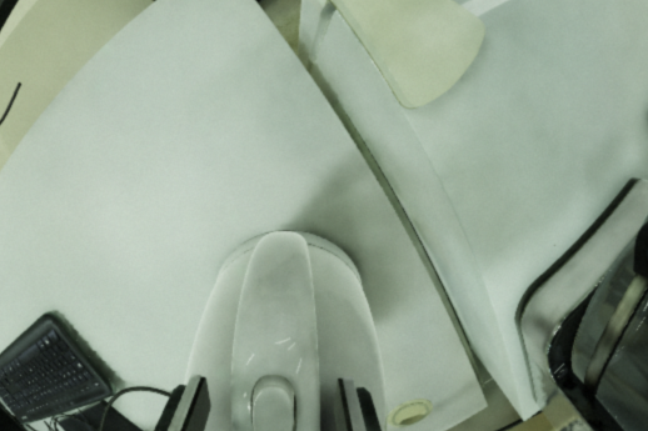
- side shift to align with the point at (299, 134): 1.8 centimetres to the right
- distance from fingertips to the point at (217, 350): 5.1 centimetres
- the point at (299, 134) forward distance from tips along the tool axis: 19.1 centimetres
